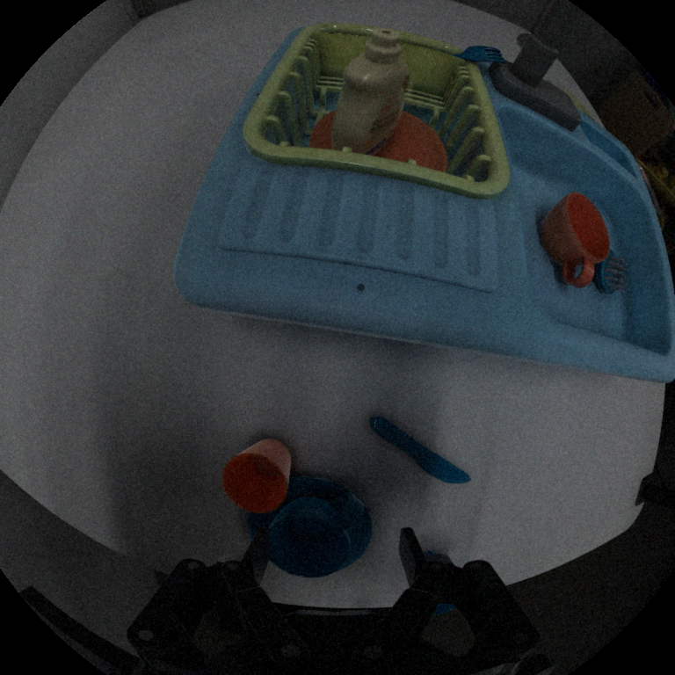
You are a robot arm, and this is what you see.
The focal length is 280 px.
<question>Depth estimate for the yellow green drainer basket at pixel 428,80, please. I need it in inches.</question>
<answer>6.1 in</answer>
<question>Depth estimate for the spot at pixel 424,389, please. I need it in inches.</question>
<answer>8.2 in</answer>
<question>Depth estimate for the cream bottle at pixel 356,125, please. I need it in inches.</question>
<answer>5.0 in</answer>
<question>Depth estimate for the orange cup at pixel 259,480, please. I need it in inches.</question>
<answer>7.2 in</answer>
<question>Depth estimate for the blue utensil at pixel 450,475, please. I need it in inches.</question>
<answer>7.8 in</answer>
